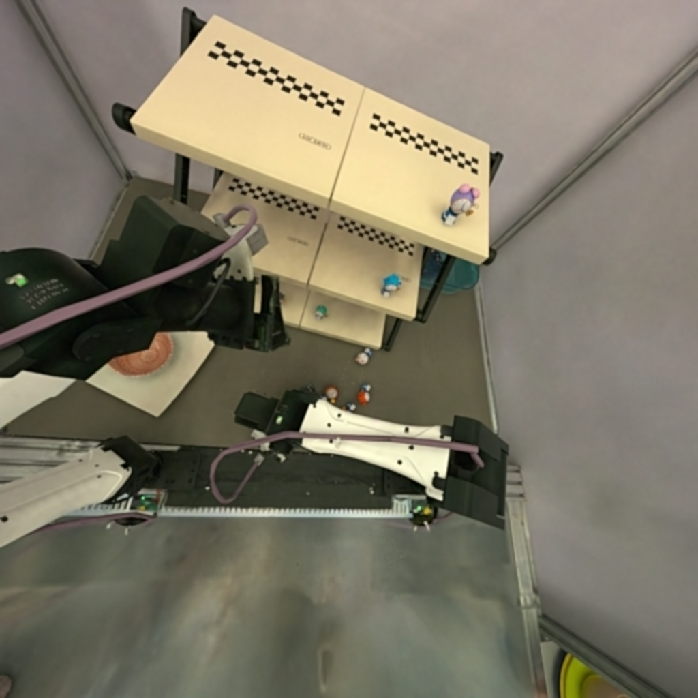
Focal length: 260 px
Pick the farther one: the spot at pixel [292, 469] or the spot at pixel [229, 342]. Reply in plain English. The spot at pixel [292, 469], I'd say.
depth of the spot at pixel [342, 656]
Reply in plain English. Looks like 0.510 m.
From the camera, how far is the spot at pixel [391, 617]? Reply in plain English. Its depth is about 0.550 m.
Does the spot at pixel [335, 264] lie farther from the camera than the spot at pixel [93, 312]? Yes
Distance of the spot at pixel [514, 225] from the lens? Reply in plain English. Estimated at 0.856 m.
